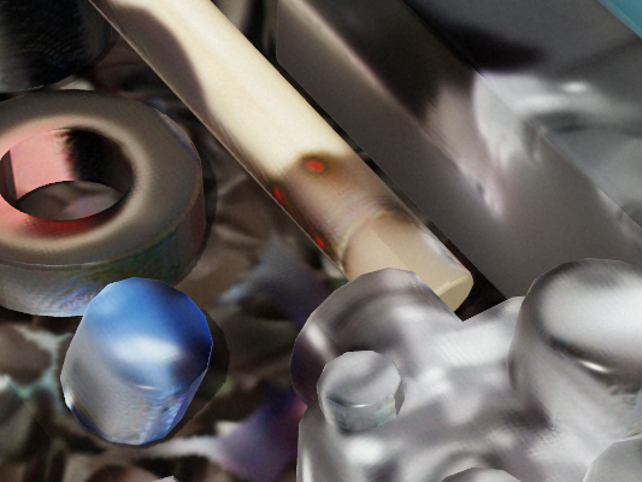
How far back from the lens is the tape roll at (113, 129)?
64 centimeters
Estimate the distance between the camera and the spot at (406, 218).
61 centimeters
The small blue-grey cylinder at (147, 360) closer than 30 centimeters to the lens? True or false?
false
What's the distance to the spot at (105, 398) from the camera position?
58 centimeters
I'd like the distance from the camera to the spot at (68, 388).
59 centimeters
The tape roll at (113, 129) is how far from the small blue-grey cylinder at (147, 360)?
8 centimeters
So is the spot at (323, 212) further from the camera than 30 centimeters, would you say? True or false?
true
